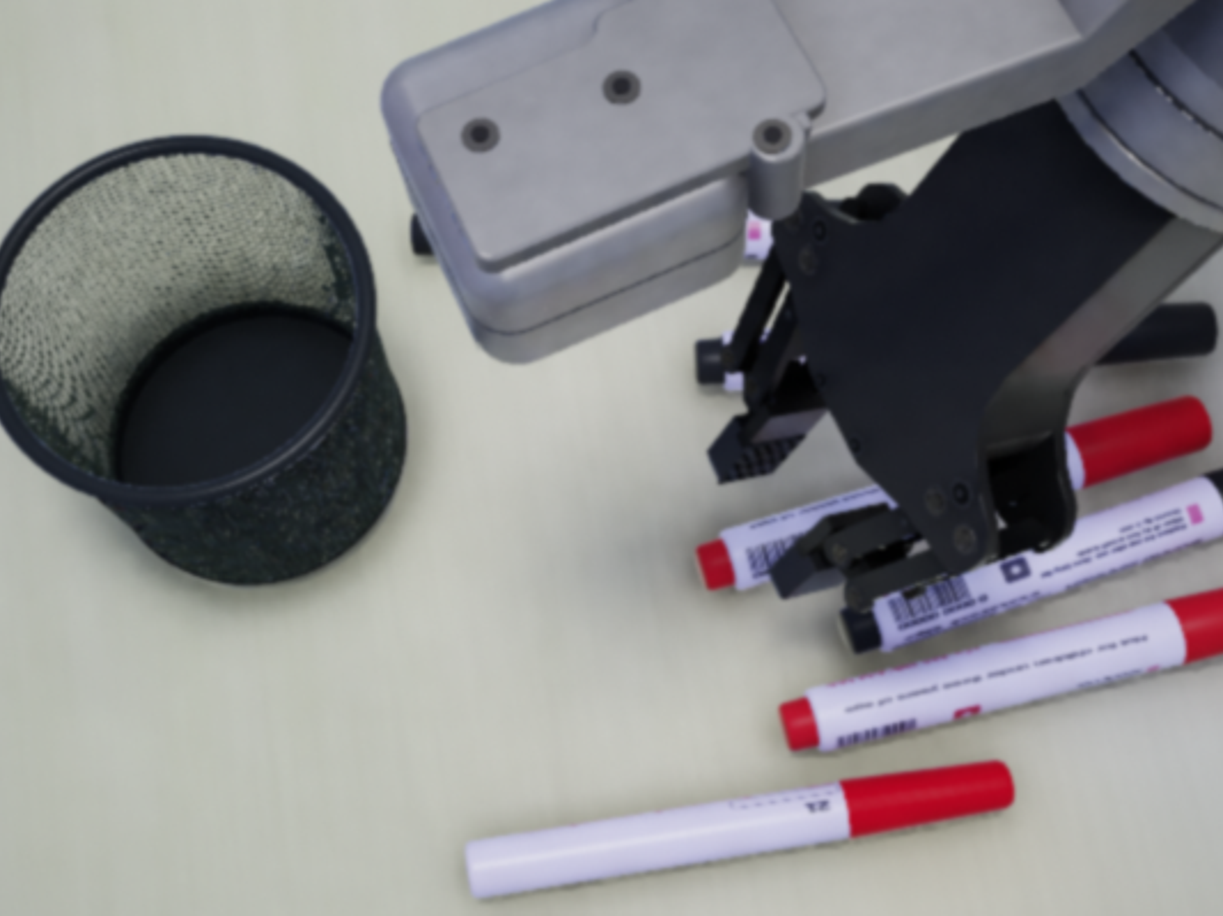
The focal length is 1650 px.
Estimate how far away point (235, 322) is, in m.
0.486
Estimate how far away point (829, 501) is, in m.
0.453
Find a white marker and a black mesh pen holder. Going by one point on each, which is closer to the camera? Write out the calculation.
White marker: at (703, 823), depth: about 42.6 cm
Black mesh pen holder: at (290, 430), depth: about 47.5 cm
Comparison: 42.6 < 47.5
Closer to the camera: white marker
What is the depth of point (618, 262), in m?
0.220
